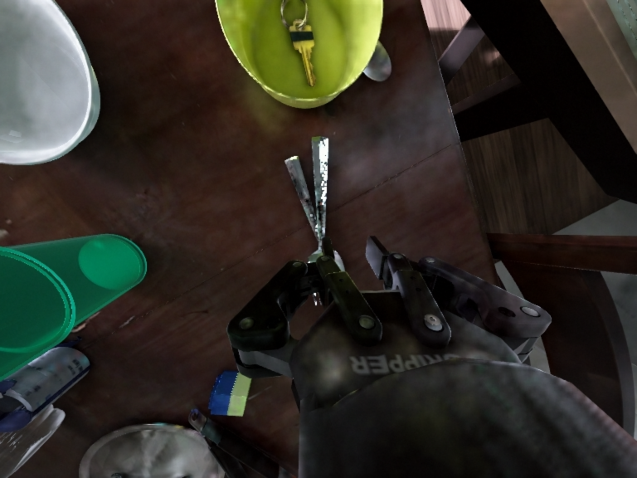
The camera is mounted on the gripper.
Relative to the camera, the key at (299,42) sits at a depth of 172 mm.
Along the camera's viewing axis, the silver utensil at (299,185) is 203 mm out.
The yellow green bowl at (244,31) lies at a distance from the black utensils at (231,447) of about 486 mm.
The estimated depth of the black utensils at (231,447) from the camera is 264 mm.
In terms of distance to the camera, between the spot at pixel (490,147) and the yellow green bowl at (244,31) the larger belongs to the spot at pixel (490,147).
The distance between the lens and the spot at pixel (170,271) is 216 mm.
The distance from the key at (299,42) to the silver utensil at (299,185) is 126 mm.
The depth of the spot at pixel (202,433) is 252 mm.
